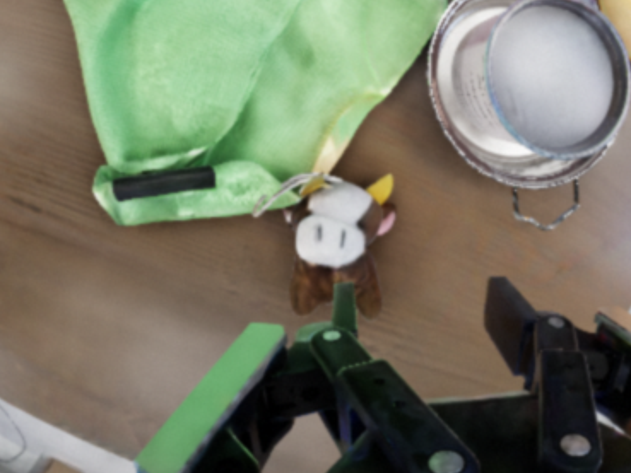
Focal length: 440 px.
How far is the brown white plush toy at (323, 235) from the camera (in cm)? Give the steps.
Real size ~ 6.0 cm
Opposite edges: (322, 303), (325, 174)
Size in the image = sqrt((325 - 322)**2 + (303 - 174)**2) = 129 px
Distance = focal length * real size / size in the image = 440 * 6.0 / 129 = 20.5 cm
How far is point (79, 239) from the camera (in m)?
0.220
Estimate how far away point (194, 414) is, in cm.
8.4
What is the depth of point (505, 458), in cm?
7.7
